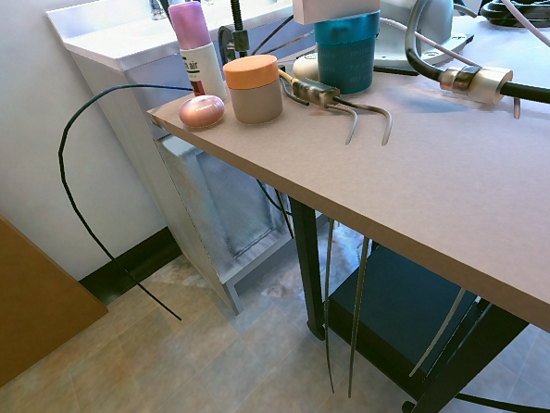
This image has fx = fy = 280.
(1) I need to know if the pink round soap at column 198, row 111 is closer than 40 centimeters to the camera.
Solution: yep
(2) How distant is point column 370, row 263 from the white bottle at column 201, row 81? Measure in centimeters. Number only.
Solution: 70.2
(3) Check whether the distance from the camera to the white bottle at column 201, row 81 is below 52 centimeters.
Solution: yep
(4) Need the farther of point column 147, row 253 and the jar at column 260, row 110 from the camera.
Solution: point column 147, row 253
